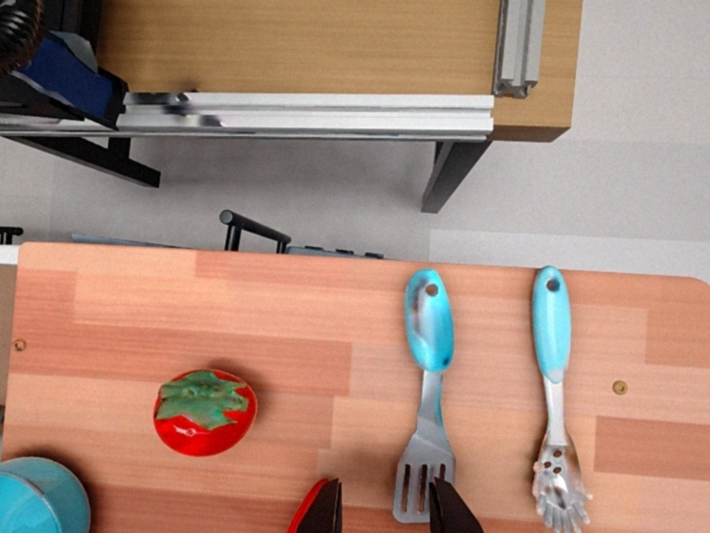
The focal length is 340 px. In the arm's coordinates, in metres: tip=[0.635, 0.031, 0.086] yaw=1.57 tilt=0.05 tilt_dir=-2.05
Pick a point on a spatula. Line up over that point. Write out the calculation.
Spatula: at (430, 449)
Going straight down, the gripper lands at: (384, 466)
Offset right in the image: about 0.024 m
Offset up in the image: about 0.012 m
Image right, in the arm's axes = (cos(yaw), sin(yaw)) = (cos(1.57), sin(1.57)) = (0.001, 1.000)
Image up, in the arm's axes = (-sin(yaw), cos(yaw)) = (-1.000, 0.001)
Move = offset right * image right + offset up * image up = 0.024 * (0.001, 1.000) + 0.012 * (-1.000, 0.001) = (-0.012, 0.024) m
New position = tip + move = (0.635, 0.031) + (-0.012, 0.024) = (0.623, 0.055) m
Distance to move = sqrt((-0.012)^2 + 0.024^2) = 0.027 m
Lined up before moving (within 0.02 m)? 0.027 >= 0.02, so no
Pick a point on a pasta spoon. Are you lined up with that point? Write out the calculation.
Pasta spoon: at (567, 501)
Going straight down, the gripper lands at: (384, 466)
Offset right in the image: about 0.093 m
Offset up in the image: about -0.011 m
Image right, in the arm's axes = (cos(yaw), sin(yaw)) = (cos(1.57), sin(1.57)) = (0.001, 1.000)
Image up, in the arm's axes = (-sin(yaw), cos(yaw)) = (-1.000, 0.001)
Move = offset right * image right + offset up * image up = 0.093 * (0.001, 1.000) + (-0.011) * (-1.000, 0.001) = (0.011, 0.093) m
New position = tip + move = (0.635, 0.031) + (0.011, 0.093) = (0.646, 0.124) m
Distance to move = sqrt(0.011^2 + 0.093^2) = 0.094 m
Lined up (within 0.02 m)? 0.094 >= 0.02, so no
